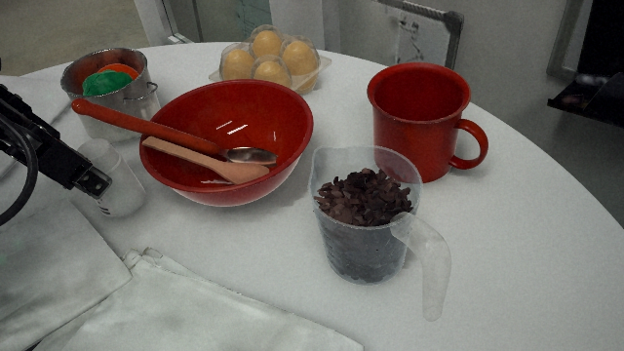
Prompt: please estimate depth for the wooden spatula @ (252, 172)
Measure in millimetres. Leave out the unit.
Response: 463

Prompt: Is the red-handled utensil @ (128, 123) nearer the camera than point (512, 1) is?
Response: Yes.

Prompt: Give the depth of the red mug @ (419, 111) relative to the camera. Measure in millimetres. Leave out the unit.
Response: 486

Prompt: please estimate depth for the clear measuring cup @ (351, 253)
Measure in millimetres. Leave out the unit.
Response: 343

Prompt: Let me know the depth of point (409, 28). Measure in millimetres. Leave out the unit.
Response: 1014

Prompt: At what distance from the camera does point (521, 172) appear in millimetres? Leave out the unit.
Response: 453

